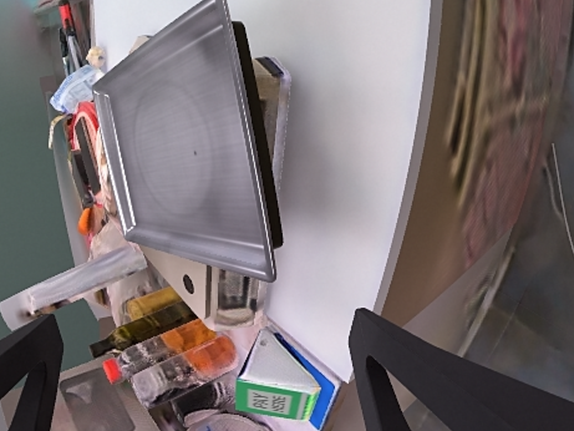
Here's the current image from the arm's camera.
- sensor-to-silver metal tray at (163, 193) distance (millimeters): 465
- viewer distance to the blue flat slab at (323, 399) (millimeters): 491
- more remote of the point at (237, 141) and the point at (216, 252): point at (216, 252)
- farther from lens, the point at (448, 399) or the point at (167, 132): point at (167, 132)
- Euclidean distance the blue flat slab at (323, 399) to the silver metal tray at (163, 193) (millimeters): 339
